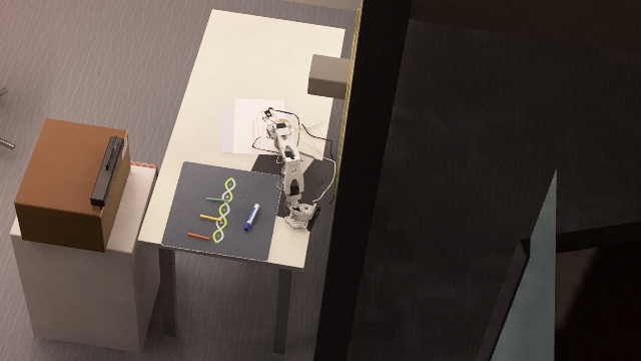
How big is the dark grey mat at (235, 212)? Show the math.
Real size ≈ 38.8 cm
Endpoints: (171, 202), (276, 219)
Size in the image = √((276 - 171)² + (219 - 202)²) = 106 px
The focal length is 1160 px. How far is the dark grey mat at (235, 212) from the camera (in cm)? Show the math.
Depth = focal length · real size / size in the image = 1160 · 38.8 / 106 = 424.6 cm
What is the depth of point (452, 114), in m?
5.614
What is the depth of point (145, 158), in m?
5.309
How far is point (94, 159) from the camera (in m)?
4.094
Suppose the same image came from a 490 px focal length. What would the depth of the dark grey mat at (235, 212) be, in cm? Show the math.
Depth = focal length · real size / size in the image = 490 · 38.8 / 106 = 179.4 cm
